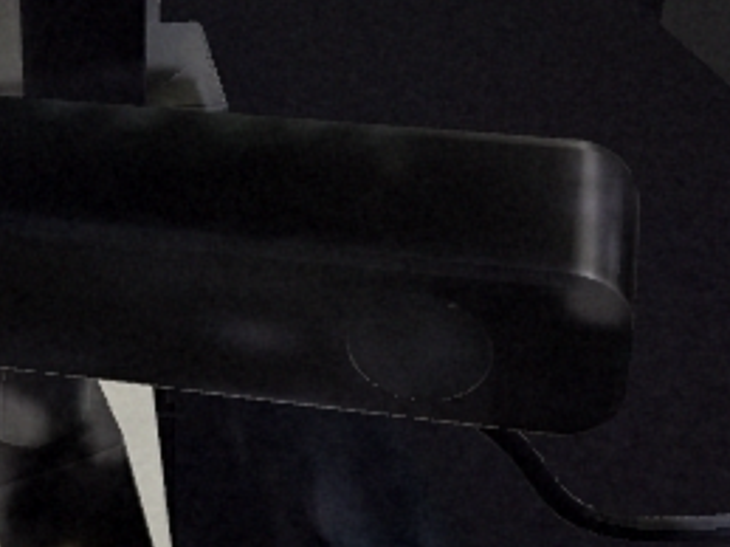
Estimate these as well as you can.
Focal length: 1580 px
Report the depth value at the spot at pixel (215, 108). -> 92.4 cm
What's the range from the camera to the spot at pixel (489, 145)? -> 22.5 cm
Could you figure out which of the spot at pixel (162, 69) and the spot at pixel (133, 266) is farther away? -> the spot at pixel (162, 69)
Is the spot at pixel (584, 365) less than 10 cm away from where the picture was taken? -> nope
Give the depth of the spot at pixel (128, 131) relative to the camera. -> 22.8 cm
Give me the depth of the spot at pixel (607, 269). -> 20.7 cm
